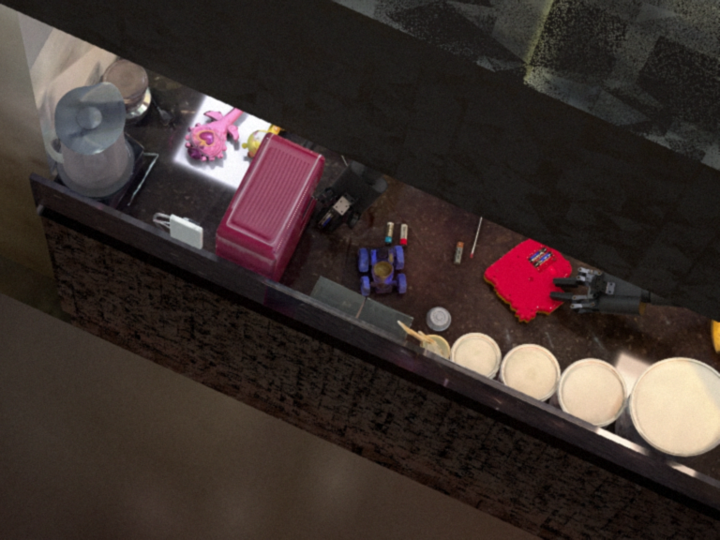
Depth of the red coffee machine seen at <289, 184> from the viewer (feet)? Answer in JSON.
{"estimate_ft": 13.2}
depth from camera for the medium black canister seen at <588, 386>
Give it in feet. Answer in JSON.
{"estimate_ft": 13.5}
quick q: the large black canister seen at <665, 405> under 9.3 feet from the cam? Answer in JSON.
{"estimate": false}
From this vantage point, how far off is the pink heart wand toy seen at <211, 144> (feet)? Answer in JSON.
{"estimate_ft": 14.2}
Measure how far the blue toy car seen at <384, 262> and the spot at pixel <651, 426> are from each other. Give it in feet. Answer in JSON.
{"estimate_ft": 2.3}
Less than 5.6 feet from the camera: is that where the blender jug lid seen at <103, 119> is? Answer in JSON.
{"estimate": false}
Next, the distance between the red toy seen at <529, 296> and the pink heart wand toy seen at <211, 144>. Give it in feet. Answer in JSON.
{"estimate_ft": 2.6}
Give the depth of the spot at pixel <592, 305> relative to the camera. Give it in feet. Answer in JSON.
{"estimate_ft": 13.8}
